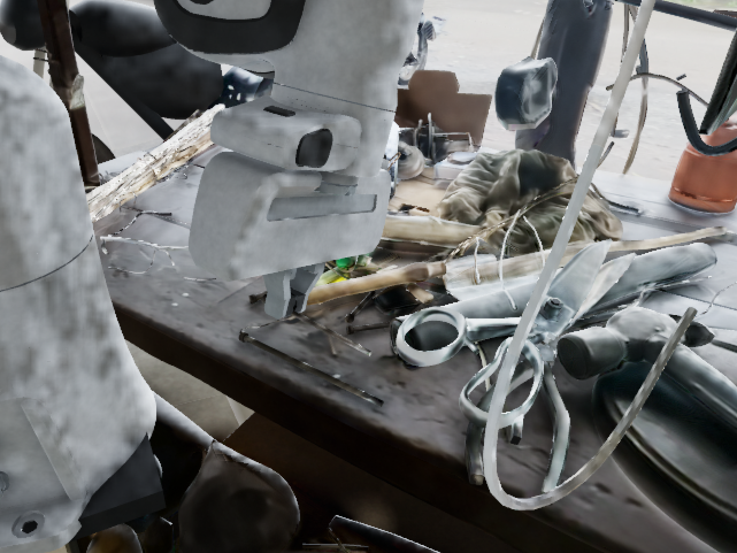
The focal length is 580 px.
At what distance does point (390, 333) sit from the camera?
1.571 feet

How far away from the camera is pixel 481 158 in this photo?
73.2 cm

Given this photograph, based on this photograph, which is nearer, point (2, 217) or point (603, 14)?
point (2, 217)

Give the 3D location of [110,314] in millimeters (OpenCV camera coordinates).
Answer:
(-156, 23, 338)

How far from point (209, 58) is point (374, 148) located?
128mm

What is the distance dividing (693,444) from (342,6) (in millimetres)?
348

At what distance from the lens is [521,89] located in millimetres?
621

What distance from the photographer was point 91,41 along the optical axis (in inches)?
75.73

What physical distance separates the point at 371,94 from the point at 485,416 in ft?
0.718

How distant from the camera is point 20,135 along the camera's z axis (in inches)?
9.56

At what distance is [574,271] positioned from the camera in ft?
1.715

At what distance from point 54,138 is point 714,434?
0.424 metres

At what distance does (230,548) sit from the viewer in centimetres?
90.6

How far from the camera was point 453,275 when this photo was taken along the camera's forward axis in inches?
22.03

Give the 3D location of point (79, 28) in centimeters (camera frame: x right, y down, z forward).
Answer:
(-99.5, -85.7, 188.8)

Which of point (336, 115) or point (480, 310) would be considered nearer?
point (336, 115)

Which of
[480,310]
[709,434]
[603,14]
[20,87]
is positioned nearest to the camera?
[20,87]

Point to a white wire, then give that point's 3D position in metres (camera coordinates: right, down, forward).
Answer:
(542, 290), at (0.025, 0.002, 0.088)
